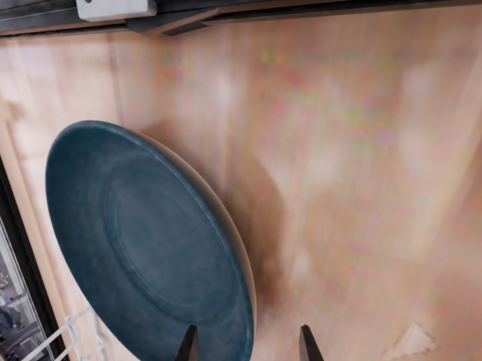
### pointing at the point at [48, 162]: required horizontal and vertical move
left: 14.2 centimetres; up: 4.7 centimetres

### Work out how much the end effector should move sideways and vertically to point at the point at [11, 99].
left: 24.8 centimetres; up: 8.8 centimetres

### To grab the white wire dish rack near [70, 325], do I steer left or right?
left

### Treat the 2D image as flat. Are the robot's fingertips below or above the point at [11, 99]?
below

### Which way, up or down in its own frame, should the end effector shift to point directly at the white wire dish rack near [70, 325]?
down

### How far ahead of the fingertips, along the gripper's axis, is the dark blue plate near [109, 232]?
11.1 centimetres

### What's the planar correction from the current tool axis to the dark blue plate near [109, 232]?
left: 12.8 centimetres; down: 2.5 centimetres

